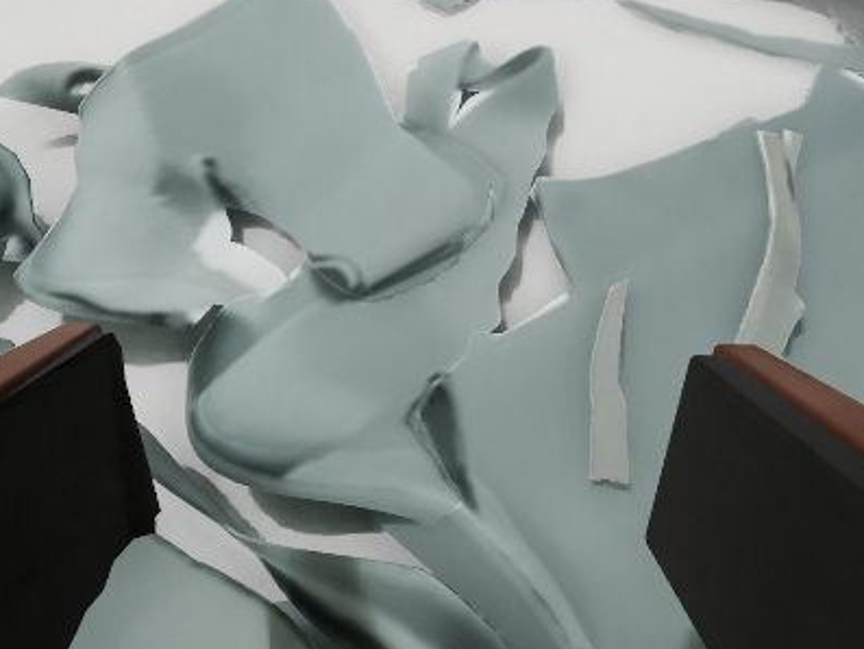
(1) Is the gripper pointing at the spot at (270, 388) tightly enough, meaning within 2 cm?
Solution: No
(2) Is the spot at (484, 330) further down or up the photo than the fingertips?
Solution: Up
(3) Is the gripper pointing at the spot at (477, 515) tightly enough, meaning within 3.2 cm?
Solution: No
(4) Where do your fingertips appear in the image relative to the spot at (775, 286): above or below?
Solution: Below
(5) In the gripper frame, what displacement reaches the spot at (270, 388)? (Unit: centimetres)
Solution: 2.7 cm left / 1.7 cm down / 5.0 cm forward
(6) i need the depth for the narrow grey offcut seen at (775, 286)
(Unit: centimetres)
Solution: Approx. 14.4 cm
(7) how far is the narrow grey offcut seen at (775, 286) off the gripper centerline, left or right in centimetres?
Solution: 9.4 cm right
